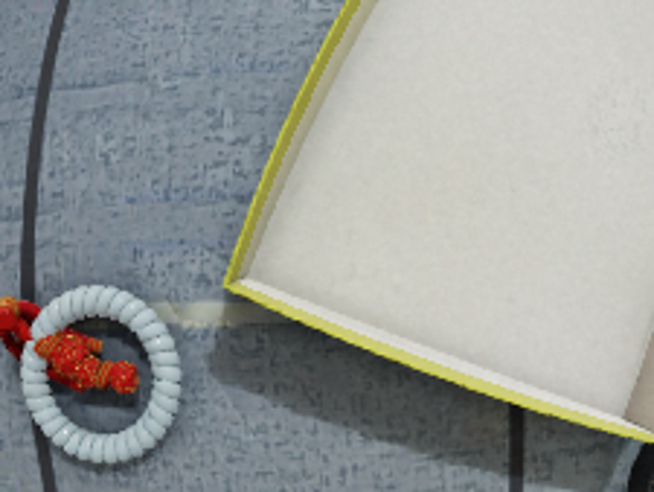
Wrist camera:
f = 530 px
Does the gap between the lens and the spot at [161, 80] exceed 10 inches? Reply YES or NO.
NO

So how far away from us is the shallow rectangular box at [475, 74] in this picture? (Unit: inches)
7.0 inches

Is the black fitness band at [646, 461] out past 4.4 inches from the camera? Reply YES or NO.
YES

How far is the spot at [635, 234] away from the black fitness band at [646, 461]? (Unit: inches)
3.5 inches

Find the distance between the blue spiral hair tie at [161, 394] and the camera. (Unit: inches)
6.1 inches

Camera-to-spot at [143, 164] range? (Unit: inches)
6.7 inches

In three-dimensional space, how far apart are the shallow rectangular box at [475, 74] and the spot at [172, 205]? (Unit: inches)
4.4 inches

If you stretched a string from the spot at [94, 231] straight to the blue spiral hair tie at [161, 394], how long would it be? (Unit: inches)
2.3 inches

